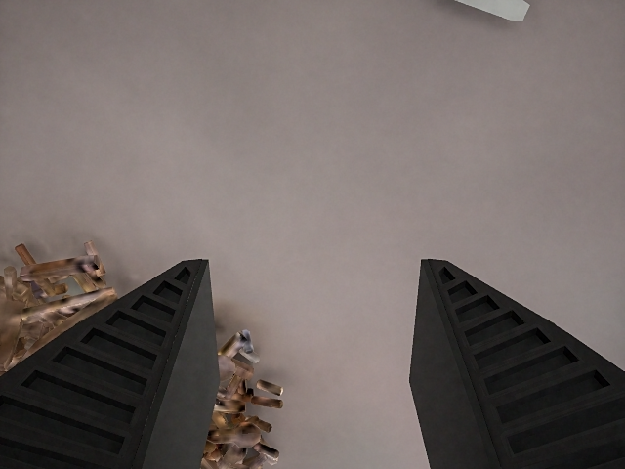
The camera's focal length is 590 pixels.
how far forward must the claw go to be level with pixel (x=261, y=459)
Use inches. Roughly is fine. roughly 2 inches
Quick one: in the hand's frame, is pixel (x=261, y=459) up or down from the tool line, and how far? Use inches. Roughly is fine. down 4 inches
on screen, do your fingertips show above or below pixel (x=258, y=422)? above
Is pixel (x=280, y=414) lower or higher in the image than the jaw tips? lower
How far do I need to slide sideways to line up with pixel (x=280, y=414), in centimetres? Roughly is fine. 1 centimetre to the left
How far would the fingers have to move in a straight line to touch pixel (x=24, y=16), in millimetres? roughly 96 millimetres
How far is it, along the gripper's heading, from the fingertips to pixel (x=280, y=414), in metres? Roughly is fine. roughly 0.05 metres
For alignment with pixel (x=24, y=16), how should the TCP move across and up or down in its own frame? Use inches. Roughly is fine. left 3 inches; up 2 inches
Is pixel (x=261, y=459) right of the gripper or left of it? left
